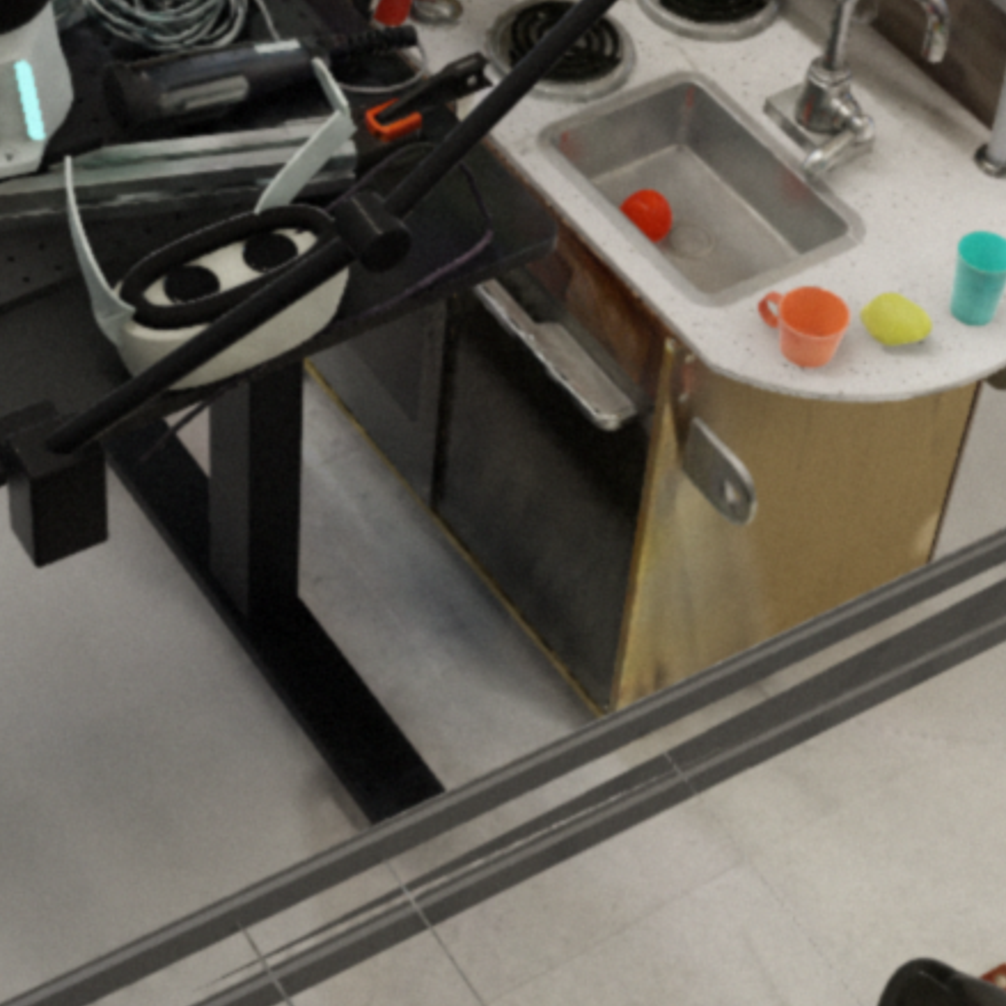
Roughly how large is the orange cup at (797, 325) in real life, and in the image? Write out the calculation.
Physical size ≈ 6.1 cm
Edge pixels: (783, 354), (817, 286)
Apparent size = √((817 − 783)² + (354 − 286)²) = 76 px
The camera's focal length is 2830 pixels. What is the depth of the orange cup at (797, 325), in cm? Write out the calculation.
Depth = focal length × physical size ÷ apparent size = 2830 × 6.1 ÷ 76 = 227.1 cm
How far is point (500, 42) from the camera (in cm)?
250.8
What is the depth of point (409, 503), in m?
2.87
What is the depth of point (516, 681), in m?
2.72
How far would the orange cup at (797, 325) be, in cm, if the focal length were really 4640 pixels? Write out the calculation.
Depth = focal length × physical size ÷ apparent size = 4640 × 6.1 ÷ 76 = 372.4 cm
